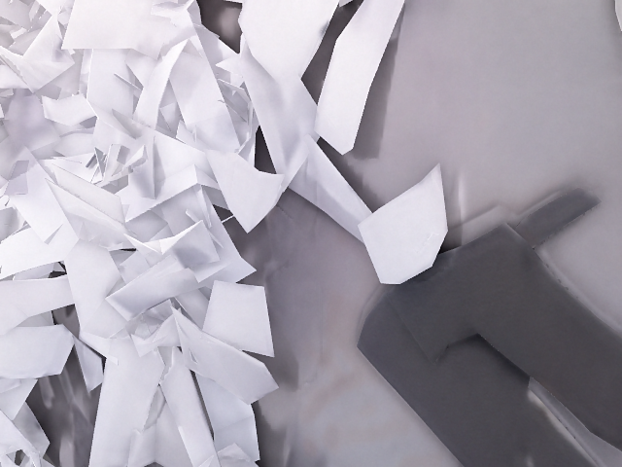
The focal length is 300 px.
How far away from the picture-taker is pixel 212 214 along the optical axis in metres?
0.30

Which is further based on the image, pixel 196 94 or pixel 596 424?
pixel 196 94

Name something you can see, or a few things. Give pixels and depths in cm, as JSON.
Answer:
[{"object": "dark grey cutout", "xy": [495, 394], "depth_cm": 26.4}, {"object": "white paper scrap", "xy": [413, 245], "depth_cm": 26.3}, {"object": "dark grey strip", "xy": [545, 218], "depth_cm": 26.9}]

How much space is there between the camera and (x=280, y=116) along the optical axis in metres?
0.33

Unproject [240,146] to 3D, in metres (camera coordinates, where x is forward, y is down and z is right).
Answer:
(0.348, -0.100, -0.081)

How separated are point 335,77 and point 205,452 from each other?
38.8 cm

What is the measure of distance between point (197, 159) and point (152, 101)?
8.2cm

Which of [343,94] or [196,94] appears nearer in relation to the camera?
[343,94]

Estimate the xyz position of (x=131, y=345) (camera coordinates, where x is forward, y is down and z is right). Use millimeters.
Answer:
(326, 121, -193)

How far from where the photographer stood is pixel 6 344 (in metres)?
0.32

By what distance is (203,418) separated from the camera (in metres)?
0.29

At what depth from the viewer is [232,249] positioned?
29.3cm

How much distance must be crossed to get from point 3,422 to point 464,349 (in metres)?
0.47

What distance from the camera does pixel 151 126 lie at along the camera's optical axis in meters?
0.30

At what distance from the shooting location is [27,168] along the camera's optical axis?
1.148 feet

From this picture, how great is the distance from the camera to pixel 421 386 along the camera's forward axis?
28.2 cm

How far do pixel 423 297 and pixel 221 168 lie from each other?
22.7cm
